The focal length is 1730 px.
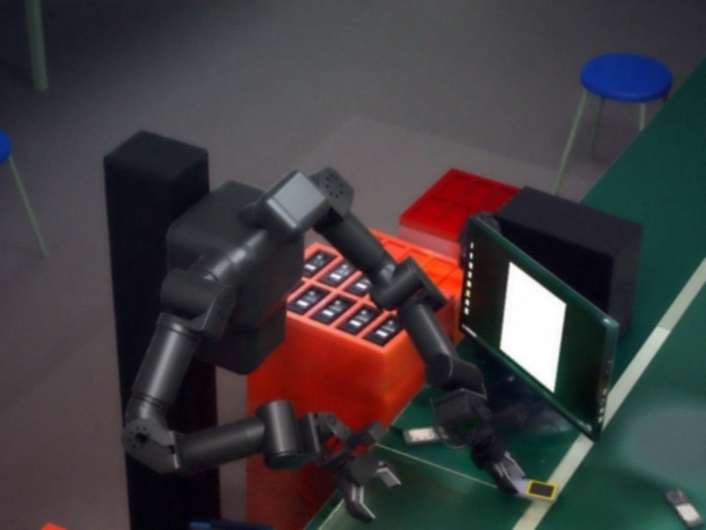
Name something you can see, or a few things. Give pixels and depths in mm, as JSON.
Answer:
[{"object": "yellow framed handset", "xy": [525, 489], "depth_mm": 3768}, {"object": "black monitor", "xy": [511, 298], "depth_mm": 3978}, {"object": "black handsets", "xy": [311, 264], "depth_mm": 4395}]

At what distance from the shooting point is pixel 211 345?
3691mm

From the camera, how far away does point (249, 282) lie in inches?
138.27

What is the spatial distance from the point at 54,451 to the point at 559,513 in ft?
6.14

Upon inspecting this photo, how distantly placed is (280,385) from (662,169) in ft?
4.63

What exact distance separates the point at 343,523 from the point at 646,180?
5.604 ft

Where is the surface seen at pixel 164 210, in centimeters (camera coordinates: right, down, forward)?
(-39.2, -11.4, 358.7)

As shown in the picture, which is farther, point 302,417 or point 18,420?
point 18,420

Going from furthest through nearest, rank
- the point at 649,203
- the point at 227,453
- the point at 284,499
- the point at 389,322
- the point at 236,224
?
the point at 649,203
the point at 284,499
the point at 389,322
the point at 236,224
the point at 227,453

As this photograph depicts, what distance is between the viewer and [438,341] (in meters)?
3.78

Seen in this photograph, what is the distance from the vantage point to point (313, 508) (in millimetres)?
4476

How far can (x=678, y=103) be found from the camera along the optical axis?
536.6cm

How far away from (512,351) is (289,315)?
554 millimetres

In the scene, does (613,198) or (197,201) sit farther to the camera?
(613,198)

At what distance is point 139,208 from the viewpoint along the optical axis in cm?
362.1

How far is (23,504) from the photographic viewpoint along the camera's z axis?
16.061 feet

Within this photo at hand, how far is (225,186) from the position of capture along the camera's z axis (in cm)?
366.1

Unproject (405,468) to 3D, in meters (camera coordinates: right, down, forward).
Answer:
(0.118, 0.460, 3.896)
